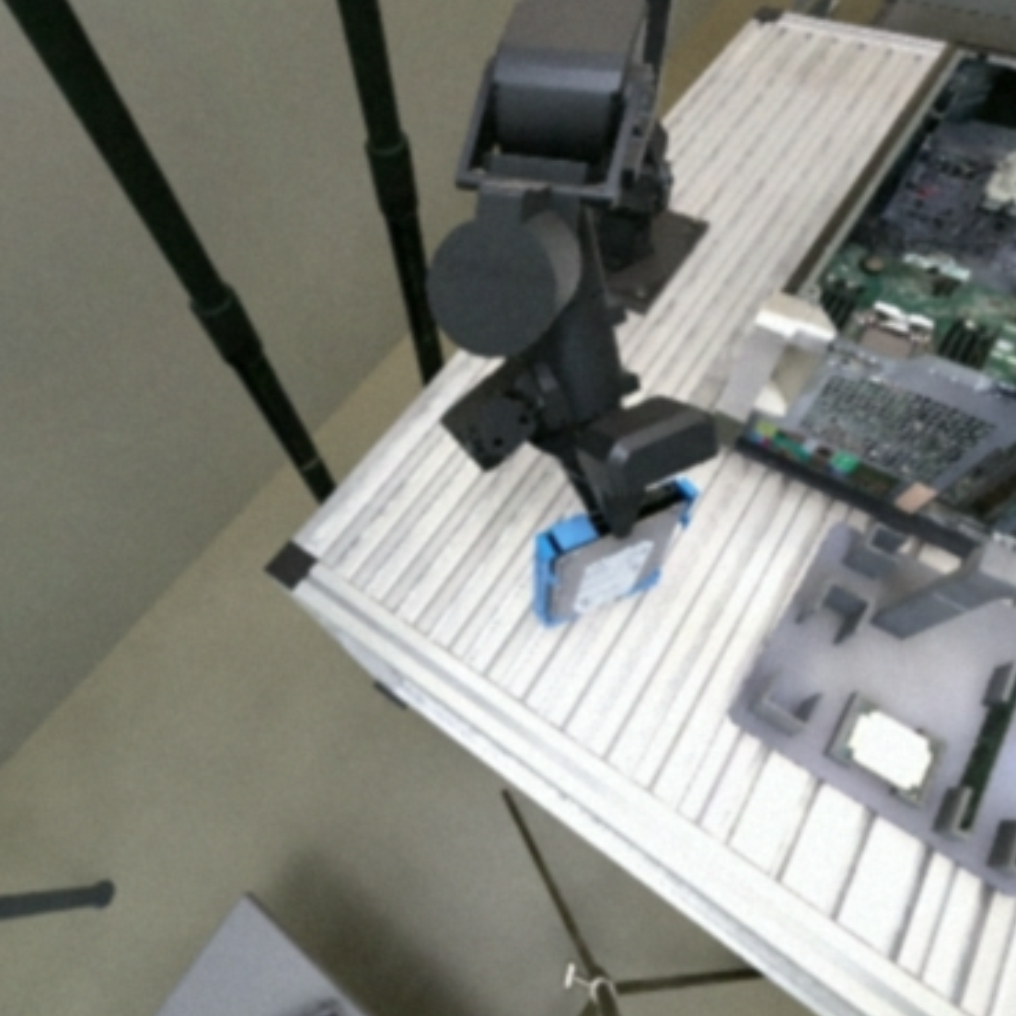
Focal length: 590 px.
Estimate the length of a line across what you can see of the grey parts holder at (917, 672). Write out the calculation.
Real span ≈ 21.4 cm
Edges: (869, 810), (1014, 552)
Apparent span = √((1014 - 869)² + (810 - 552)²) = 296 px
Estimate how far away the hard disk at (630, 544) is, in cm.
42.6
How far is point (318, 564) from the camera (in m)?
0.591
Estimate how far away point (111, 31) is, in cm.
75.0
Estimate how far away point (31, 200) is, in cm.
76.7
